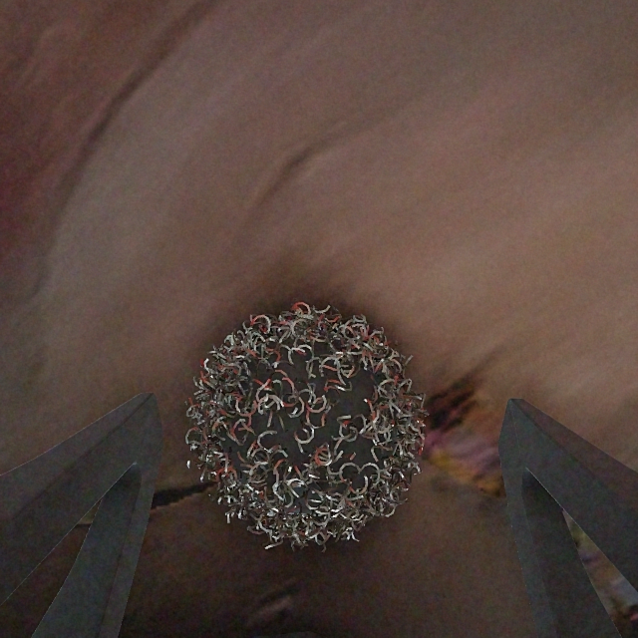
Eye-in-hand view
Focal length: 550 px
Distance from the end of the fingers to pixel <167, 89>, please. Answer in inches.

3.7 in

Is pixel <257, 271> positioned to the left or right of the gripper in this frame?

Left

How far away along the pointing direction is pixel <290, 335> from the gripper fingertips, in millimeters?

16 mm

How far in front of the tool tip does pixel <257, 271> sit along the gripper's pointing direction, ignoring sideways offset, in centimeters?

3.9 cm

